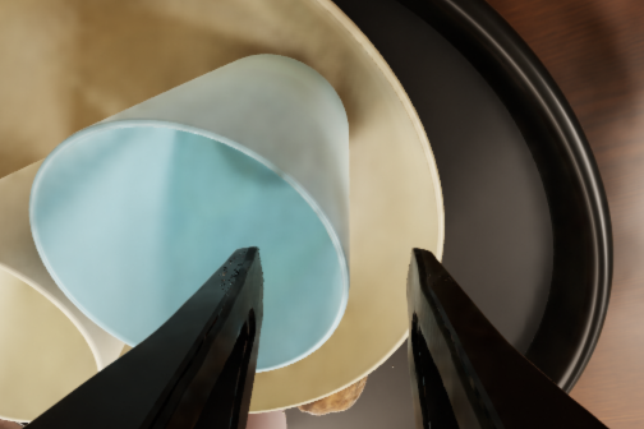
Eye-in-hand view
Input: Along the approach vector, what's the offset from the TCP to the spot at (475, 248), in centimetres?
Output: 8.0 centimetres
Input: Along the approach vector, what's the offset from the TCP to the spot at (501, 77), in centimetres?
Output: 7.6 centimetres
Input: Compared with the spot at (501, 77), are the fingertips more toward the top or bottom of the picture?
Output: bottom
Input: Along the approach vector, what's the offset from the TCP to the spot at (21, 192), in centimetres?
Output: 3.7 centimetres
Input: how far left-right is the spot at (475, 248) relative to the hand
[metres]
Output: 0.062 metres to the right
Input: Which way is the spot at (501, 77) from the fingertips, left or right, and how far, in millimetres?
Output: 55 millimetres to the right
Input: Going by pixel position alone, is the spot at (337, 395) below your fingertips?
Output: yes
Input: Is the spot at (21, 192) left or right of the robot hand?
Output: left
